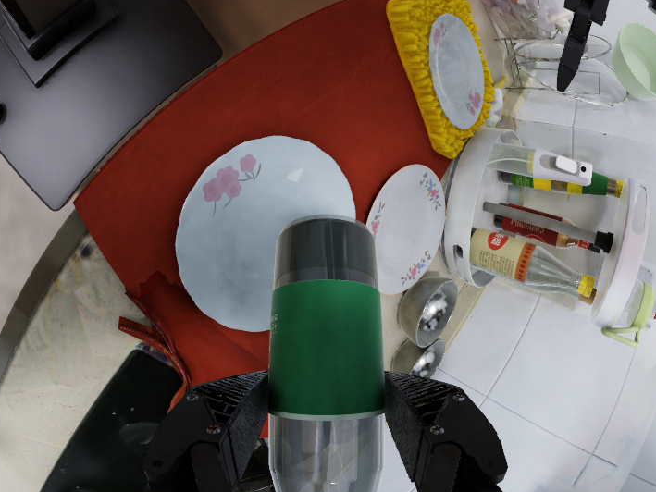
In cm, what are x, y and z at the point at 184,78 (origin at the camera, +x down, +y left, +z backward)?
(-40.9, 34.7, -56.5)

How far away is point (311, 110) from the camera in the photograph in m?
0.240

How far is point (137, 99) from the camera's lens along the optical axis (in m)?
0.513

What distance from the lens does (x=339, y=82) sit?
0.248 m

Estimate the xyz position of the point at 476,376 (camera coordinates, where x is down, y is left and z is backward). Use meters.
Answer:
(0.243, -0.277, -0.456)

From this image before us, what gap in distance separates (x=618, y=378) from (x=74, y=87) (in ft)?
4.056

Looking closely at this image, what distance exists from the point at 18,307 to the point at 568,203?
84.2cm

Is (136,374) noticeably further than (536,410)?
No

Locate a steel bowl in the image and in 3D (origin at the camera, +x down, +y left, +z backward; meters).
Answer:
(427,316), at (0.118, -0.167, -0.457)

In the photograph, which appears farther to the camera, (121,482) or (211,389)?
(121,482)

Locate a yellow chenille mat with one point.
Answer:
(426,6)

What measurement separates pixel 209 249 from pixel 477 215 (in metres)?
0.458

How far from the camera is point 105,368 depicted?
0.601 ft

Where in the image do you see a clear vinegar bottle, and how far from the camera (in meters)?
(516, 252), 0.369 meters

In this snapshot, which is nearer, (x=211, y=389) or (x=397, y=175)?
(x=211, y=389)

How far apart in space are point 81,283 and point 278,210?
0.175m

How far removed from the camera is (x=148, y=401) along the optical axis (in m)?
0.210

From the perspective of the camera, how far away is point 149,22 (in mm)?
454

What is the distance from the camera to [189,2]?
57.2 cm

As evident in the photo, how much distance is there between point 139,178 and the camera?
0.171 m

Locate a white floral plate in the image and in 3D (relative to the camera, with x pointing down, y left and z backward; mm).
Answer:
(414, 227), at (-26, -116, -380)
